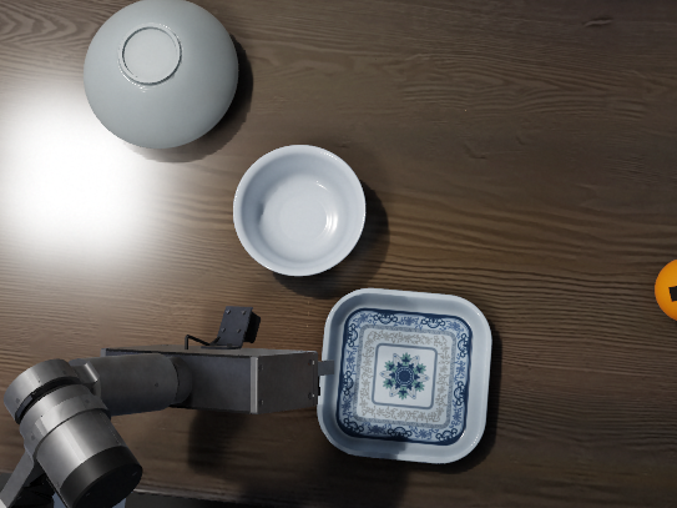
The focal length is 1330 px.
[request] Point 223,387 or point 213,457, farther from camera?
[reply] point 213,457
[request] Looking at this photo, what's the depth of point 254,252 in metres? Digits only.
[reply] 1.18
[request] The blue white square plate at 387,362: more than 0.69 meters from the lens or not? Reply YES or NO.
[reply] YES
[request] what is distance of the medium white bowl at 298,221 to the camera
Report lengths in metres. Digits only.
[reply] 1.23
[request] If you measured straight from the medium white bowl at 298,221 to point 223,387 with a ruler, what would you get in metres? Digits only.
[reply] 0.28
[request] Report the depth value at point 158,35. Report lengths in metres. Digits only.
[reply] 1.18
